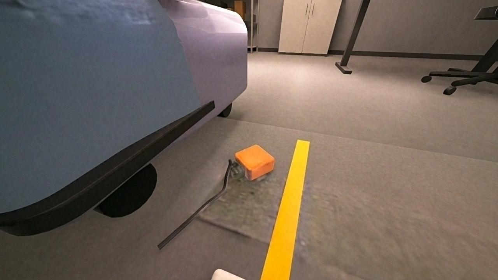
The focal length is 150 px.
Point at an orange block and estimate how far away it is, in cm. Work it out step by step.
Location: (249, 157)
Opposite edges: (243, 149), (257, 177)
Apparent span = √((257 - 243)² + (177 - 149)²) = 31 px
Actual span ≈ 9.1 cm
Depth = focal length × actual span / apparent span = 150 × 9.1 / 31 = 44.0 cm
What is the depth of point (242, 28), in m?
0.52
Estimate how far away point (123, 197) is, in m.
0.29
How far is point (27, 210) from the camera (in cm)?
15.7
